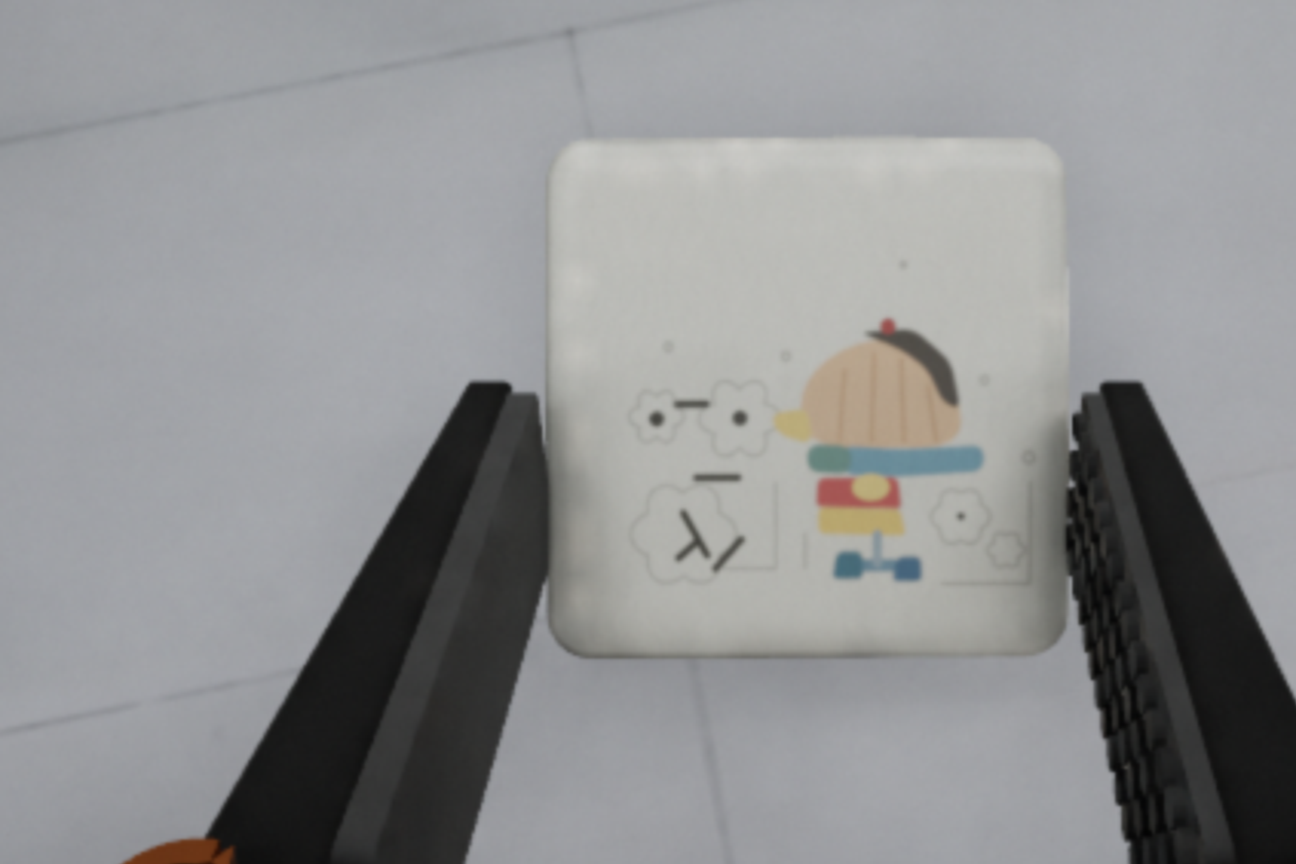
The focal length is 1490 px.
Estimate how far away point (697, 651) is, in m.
0.162
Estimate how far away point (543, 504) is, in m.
0.160
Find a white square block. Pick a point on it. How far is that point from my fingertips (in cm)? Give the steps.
Where the fingertips would meet: pixel (807, 444), depth ≈ 16.6 cm
White square block: pixel (813, 298), depth ≈ 16.2 cm
Ahead = object depth - fingertip depth = 16.2 - 16.6 = -0.4 cm
Right of the fingertips ≈ 0.1 cm
Down from the fingertips ≈ -1.6 cm
Distance = sqrt(ahead^2 + right^2 + down^2) = sqrt((-0.4)^2 + 0.1^2 + (-1.6)^2) = 1.7 cm
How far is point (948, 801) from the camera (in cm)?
23.8
